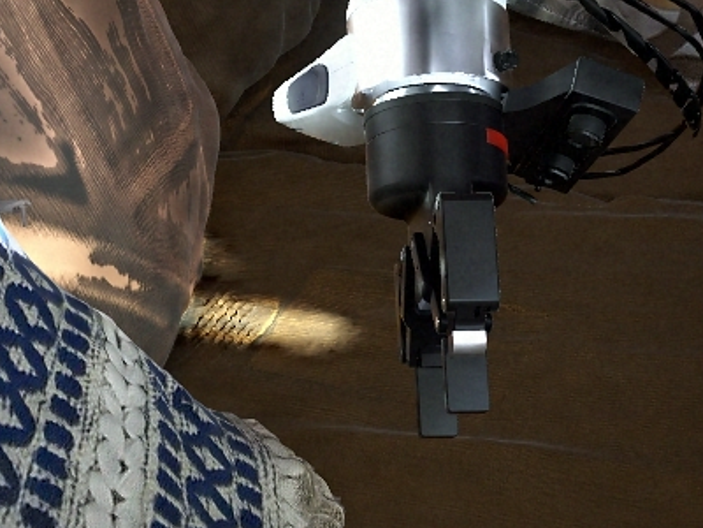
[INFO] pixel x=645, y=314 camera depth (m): 1.211
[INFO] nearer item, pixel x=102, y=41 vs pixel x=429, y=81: pixel x=429, y=81
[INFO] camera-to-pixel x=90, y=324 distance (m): 0.927
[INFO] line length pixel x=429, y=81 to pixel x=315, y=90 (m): 0.073
